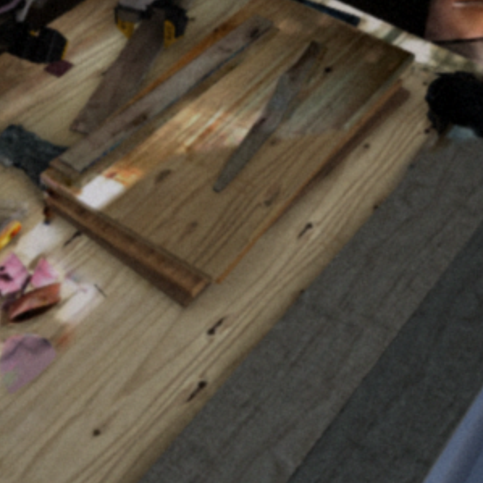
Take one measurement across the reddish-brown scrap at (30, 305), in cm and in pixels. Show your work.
Physical size ≈ 9.3 cm
Edges: (0, 320), (61, 290)
Apparent size = √((61 - 0)² + (320 - 290)²) = 68 px
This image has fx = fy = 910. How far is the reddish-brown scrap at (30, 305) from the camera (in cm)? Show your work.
Distance = focal length · physical size / apparent size = 910 · 9.3 / 68 = 124.5 cm
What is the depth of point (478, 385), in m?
1.19
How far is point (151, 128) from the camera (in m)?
1.47
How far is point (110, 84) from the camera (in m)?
1.63
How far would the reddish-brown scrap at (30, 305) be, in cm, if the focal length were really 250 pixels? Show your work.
Distance = focal length · physical size / apparent size = 250 · 9.3 / 68 = 34.2 cm
